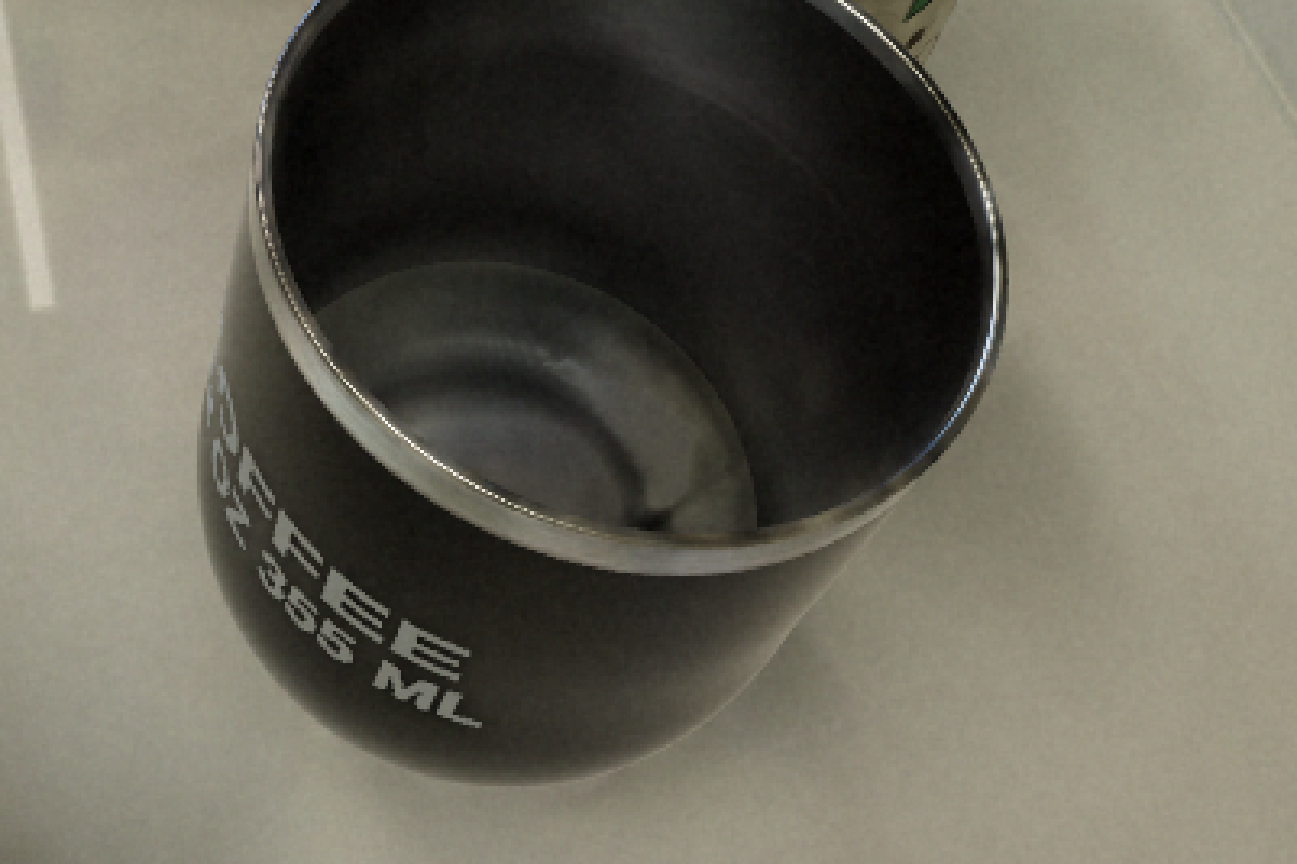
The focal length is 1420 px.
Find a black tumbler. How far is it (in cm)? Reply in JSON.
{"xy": [460, 347], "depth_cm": 23.8}
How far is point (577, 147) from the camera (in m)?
0.203
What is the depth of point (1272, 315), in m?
0.312
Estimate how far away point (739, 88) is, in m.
0.183
